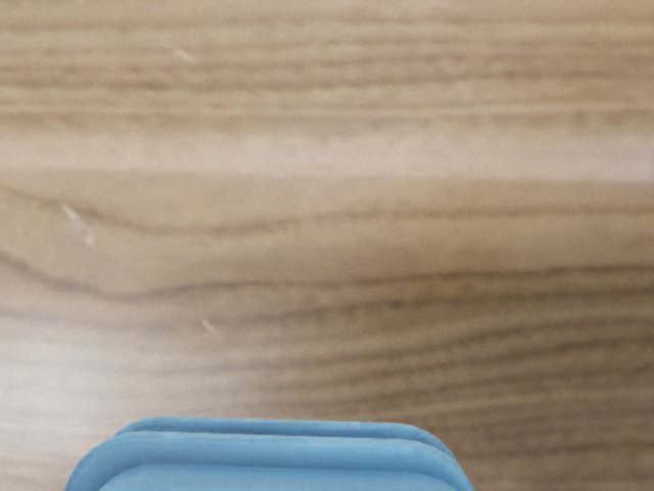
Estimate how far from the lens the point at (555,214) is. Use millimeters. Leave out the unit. 185
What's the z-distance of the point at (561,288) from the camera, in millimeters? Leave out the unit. 183
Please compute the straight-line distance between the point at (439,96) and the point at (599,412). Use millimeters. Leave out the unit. 92
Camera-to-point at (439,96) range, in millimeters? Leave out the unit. 187
